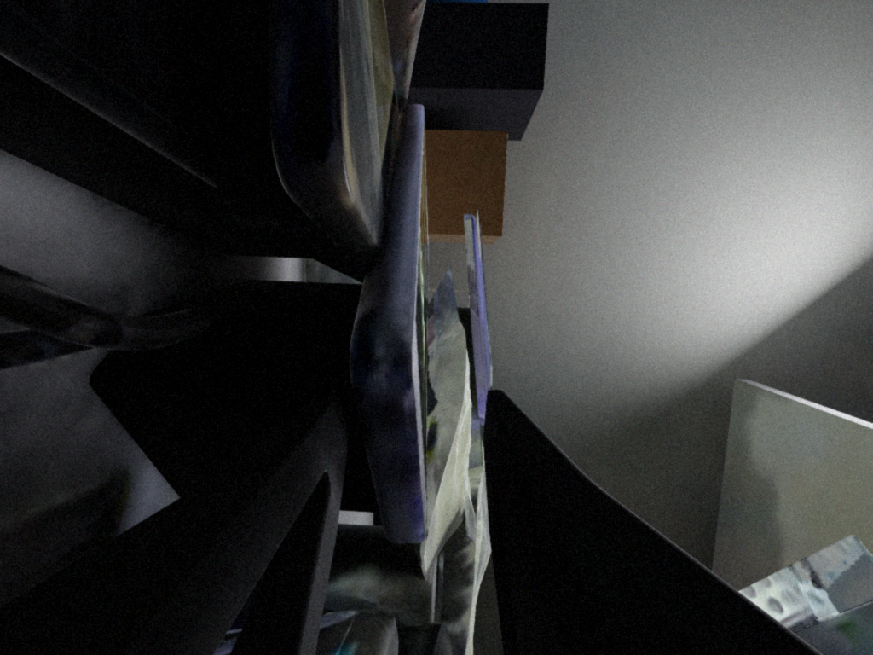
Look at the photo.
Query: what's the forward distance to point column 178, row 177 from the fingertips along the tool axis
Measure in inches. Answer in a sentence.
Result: The gripper's remaining advance to be level with point column 178, row 177 is 1.3 inches.
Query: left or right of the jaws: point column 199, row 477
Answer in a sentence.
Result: For alignment with point column 199, row 477, the direction of travel is left.
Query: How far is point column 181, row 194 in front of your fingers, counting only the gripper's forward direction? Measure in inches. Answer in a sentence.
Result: Point column 181, row 194 lies ahead of the gripper tips, along the gripper axis, by 1.7 inches.
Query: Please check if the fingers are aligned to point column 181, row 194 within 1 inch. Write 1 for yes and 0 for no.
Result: 0
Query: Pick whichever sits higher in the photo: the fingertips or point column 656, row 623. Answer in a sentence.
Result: In the photo, the fingertips appear higher than point column 656, row 623.
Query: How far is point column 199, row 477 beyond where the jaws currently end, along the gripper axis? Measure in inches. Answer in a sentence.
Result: The approach depth from the fingertips to point column 199, row 477 is about 1.1 inches.
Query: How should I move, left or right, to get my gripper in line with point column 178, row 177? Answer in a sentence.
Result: The side of the gripper that point column 178, row 177 is on is the left.
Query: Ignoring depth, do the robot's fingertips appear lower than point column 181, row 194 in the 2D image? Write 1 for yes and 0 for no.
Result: 1.
